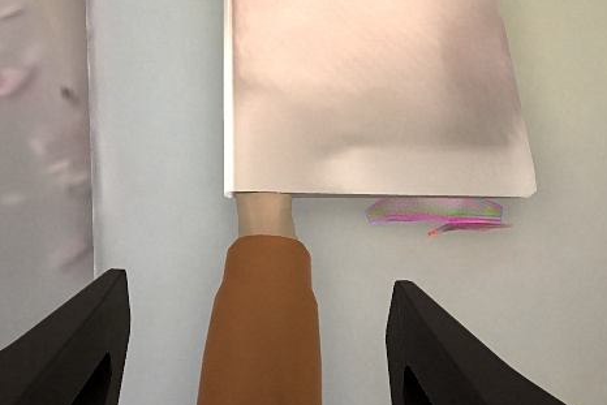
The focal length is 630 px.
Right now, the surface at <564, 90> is 5.3 inches from the gripper tips.
